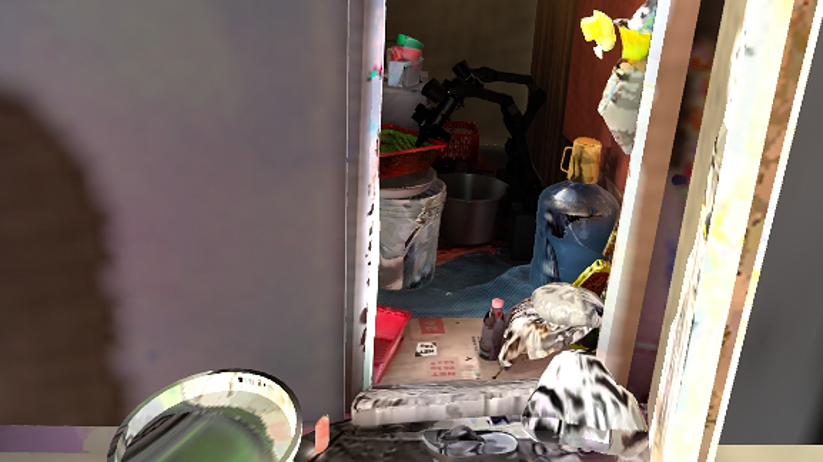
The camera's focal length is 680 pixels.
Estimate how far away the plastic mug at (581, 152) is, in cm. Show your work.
True size ≈ 14.8 cm
Edge pixels: (578, 182), (583, 136)
Apparent size = √((583 − 578)² + (182 − 136)²) = 46 px
Depth = focal length × true size / apparent size = 680 × 14.8 / 46 = 218.8 cm
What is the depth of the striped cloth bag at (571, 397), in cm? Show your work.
True size ≈ 24.1 cm
Edge pixels: (533, 391), (640, 410)
Apparent size = √((640 − 533)² + (410 − 391)²) = 109 px
Depth = focal length × true size / apparent size = 680 × 24.1 / 109 = 150.3 cm
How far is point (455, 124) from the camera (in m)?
3.34
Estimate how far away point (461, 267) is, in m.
2.52
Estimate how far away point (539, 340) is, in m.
1.85
